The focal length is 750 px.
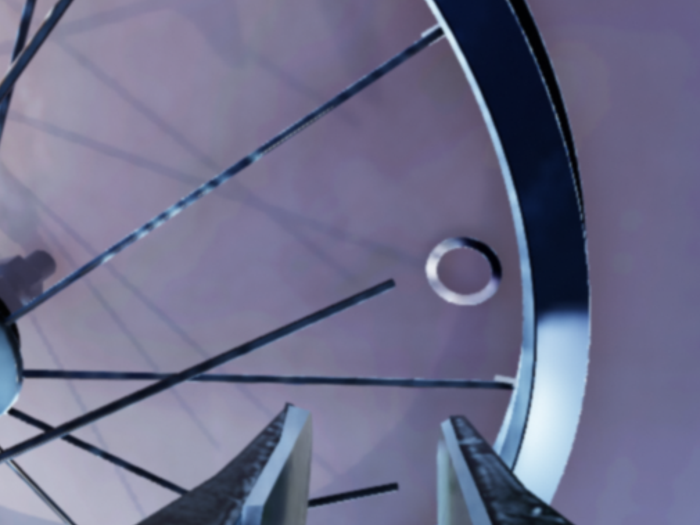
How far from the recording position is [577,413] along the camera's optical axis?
158 millimetres

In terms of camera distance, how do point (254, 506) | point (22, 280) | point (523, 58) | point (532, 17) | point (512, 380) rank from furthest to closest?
point (22, 280) > point (512, 380) > point (532, 17) > point (523, 58) > point (254, 506)

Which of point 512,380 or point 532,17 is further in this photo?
point 512,380

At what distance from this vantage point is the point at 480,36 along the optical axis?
12.9 cm

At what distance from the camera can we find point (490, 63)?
131mm

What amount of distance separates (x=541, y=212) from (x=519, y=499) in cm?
6.1

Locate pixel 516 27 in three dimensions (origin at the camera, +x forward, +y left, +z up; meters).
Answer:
(0.126, -0.028, 0.040)

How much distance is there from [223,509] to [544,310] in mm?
82

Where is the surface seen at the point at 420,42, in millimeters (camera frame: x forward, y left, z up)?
(142, -13, 42)

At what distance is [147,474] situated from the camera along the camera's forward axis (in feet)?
0.630

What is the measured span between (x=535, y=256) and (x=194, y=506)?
0.083m

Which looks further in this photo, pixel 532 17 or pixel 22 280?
pixel 22 280

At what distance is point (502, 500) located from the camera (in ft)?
0.315

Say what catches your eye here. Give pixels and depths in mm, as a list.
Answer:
- small steel washer [467, 241]: 174 mm

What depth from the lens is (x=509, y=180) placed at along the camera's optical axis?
14.2cm

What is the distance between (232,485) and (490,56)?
8.3cm

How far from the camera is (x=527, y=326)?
0.516ft

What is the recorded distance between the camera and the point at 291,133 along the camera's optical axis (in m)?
0.149
